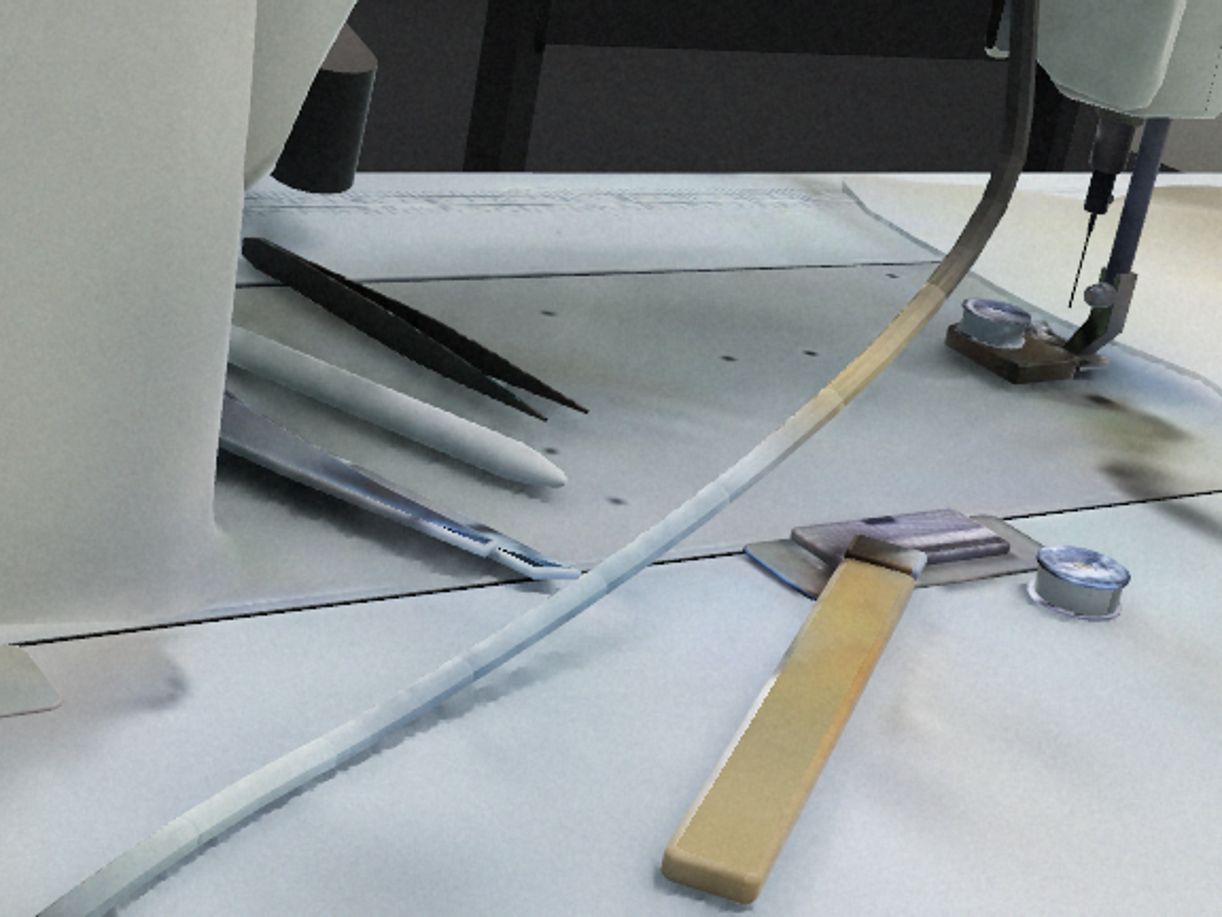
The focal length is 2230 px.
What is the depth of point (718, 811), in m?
0.379
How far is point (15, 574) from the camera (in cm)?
40.7
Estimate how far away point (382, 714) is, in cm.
38.8
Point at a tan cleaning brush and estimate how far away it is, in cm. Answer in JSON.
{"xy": [760, 775], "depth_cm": 39.3}
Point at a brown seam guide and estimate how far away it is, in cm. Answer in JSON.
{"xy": [1027, 370], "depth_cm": 64.1}
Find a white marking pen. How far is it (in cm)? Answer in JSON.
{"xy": [402, 419], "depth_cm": 52.1}
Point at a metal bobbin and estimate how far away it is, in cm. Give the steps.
Position in the image: (1059, 580)
Edges: (1037, 572), (1121, 593)
Apparent size = √((1121 - 1037)² + (593 - 572)²) = 87 px
Physical size ≈ 1.9 cm
Depth = focal length · physical size / apparent size = 2230 · 1.9 / 87 = 48.7 cm
